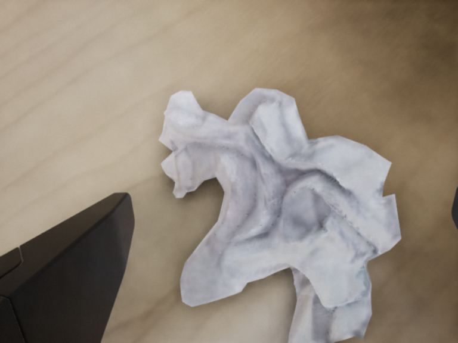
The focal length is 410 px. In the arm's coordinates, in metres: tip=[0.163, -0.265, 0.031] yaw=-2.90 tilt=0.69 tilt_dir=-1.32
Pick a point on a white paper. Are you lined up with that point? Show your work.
White paper: pixel (290, 186)
Where the gripper would land, going straight down: (284, 215)
Offset right in the picture ≈ 0.003 m
Offset up in the picture ≈ 0.012 m
Picture right, in the arm's axes = (cos(yaw), sin(yaw)) = (cos(-2.90), sin(-2.90)) = (-0.971, -0.239)
Picture up, in the arm's axes = (-sin(yaw), cos(yaw)) = (0.239, -0.971)
Move = offset right · picture right + offset up · picture up = 0.003 · (-0.971, -0.239) + 0.012 · (0.239, -0.971) = (0.000, -0.012) m
Goal = tip + move = (0.163, -0.265) + (0.000, -0.012) = (0.163, -0.277) m
Length of the move = √(0.000² + (-0.012)²) = 0.012 m
Lined up (within 0.02 m)? 0.012 < 0.02, so yes
